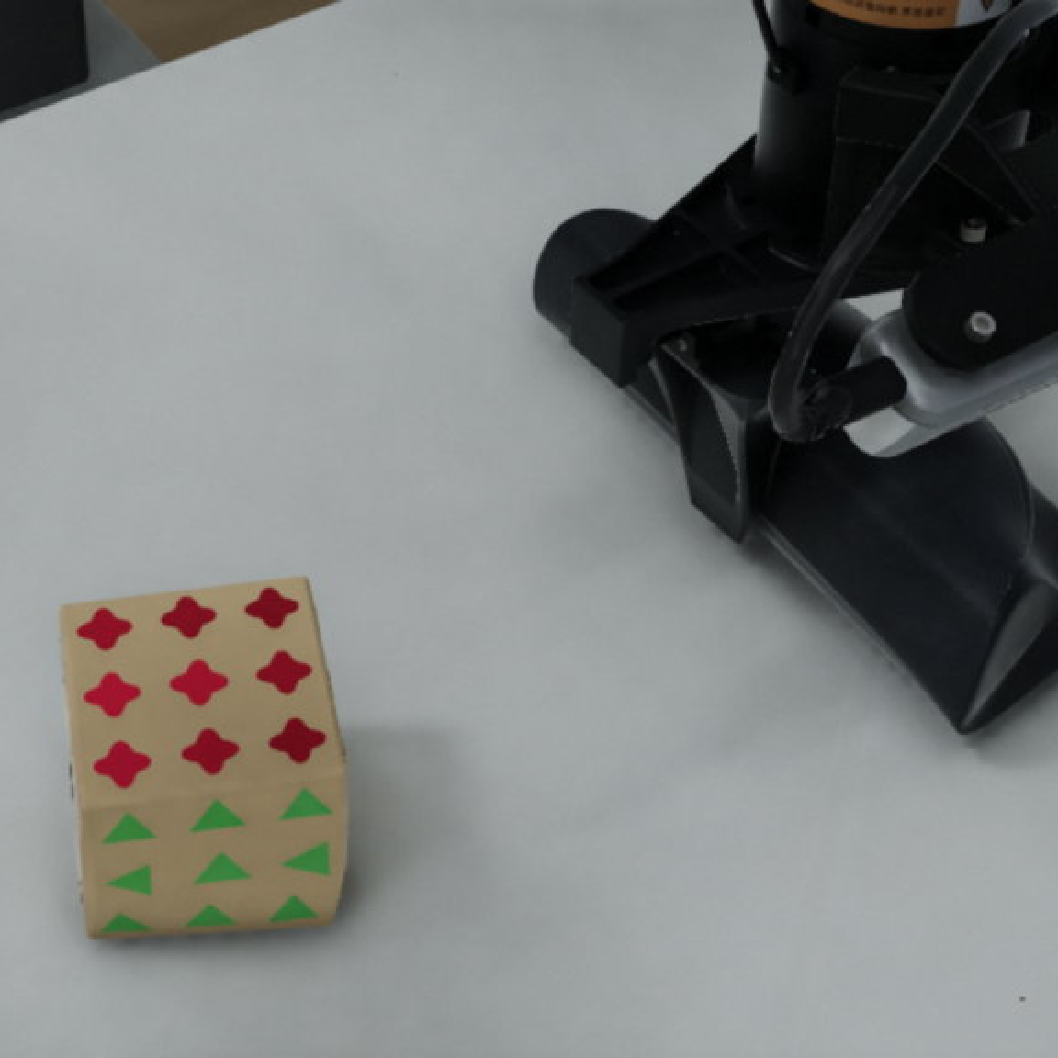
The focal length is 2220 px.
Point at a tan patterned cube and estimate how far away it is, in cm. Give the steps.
Pixel: (188, 765)
Opposite edges: (193, 590), (221, 931)
Apparent size = √((221 − 193)² + (931 − 590)²) = 342 px
Real size ≈ 7.6 cm
Distance = focal length × real size / apparent size = 2220 × 7.6 / 342 = 49.3 cm
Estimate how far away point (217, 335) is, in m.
0.64
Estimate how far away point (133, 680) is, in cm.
47.9
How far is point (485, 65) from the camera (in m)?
0.73
